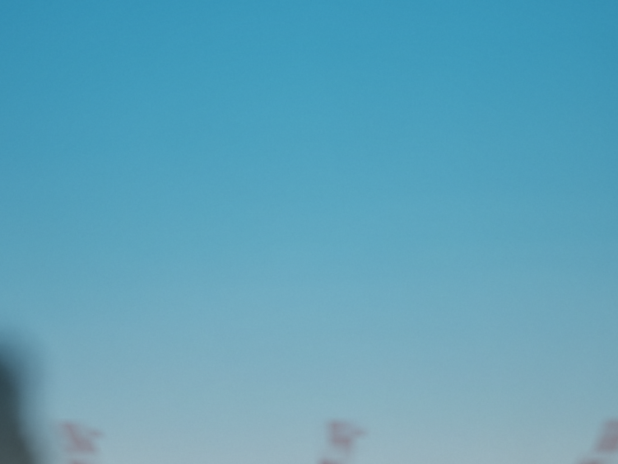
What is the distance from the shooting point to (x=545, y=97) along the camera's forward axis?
0.020 meters

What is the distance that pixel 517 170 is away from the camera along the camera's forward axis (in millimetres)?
22

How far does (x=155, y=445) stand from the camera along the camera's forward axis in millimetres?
34

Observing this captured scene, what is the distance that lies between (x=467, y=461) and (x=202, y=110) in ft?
0.087

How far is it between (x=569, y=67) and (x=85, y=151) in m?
0.019

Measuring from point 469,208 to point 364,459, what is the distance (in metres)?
0.019

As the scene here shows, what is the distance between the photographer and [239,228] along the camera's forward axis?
25mm

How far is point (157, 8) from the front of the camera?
0.064ft

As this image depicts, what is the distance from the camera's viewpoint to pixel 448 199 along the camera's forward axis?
0.023 meters

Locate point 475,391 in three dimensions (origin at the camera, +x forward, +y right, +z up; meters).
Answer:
(0.030, 0.009, -0.009)

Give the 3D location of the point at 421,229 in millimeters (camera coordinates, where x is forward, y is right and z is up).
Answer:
(24, 5, 0)

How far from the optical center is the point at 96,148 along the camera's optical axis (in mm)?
23

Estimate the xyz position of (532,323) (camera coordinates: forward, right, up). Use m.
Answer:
(0.027, 0.011, -0.005)

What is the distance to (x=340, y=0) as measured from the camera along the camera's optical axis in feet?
0.062

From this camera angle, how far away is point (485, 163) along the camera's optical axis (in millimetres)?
22
